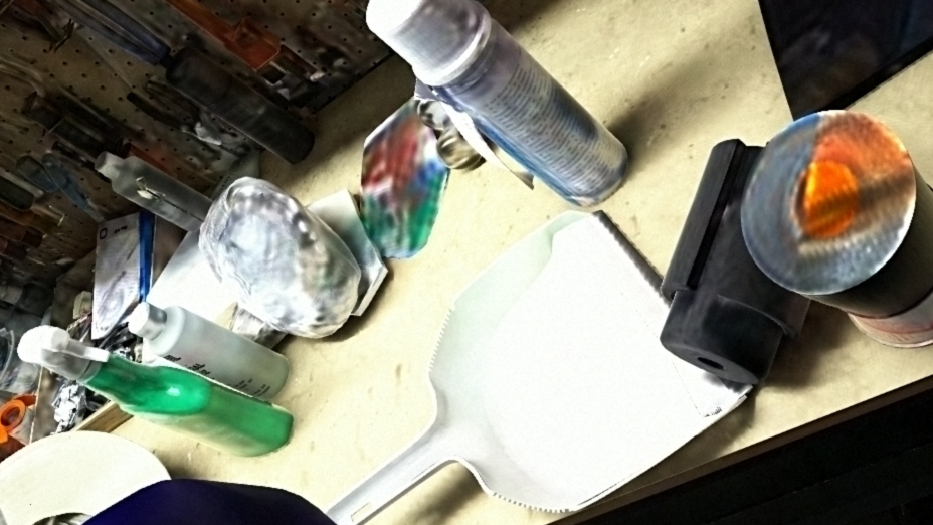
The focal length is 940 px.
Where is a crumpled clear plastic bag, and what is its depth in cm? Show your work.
Position in the image: (284, 242)
Edges: (212, 204), (347, 317)
Size in the image = √((347 - 212)² + (317 - 204)²) = 176 px
Actual size ≈ 17.9 cm
Distance from the camera = focal length × actual size / size in the image = 940 × 17.9 / 176 = 95.6 cm
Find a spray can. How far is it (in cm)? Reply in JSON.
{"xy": [510, 112], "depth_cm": 71.1}
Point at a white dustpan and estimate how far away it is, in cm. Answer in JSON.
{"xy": [501, 379], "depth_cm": 78.8}
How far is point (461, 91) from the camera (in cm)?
69.0
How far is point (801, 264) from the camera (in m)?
0.502
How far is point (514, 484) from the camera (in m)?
0.700
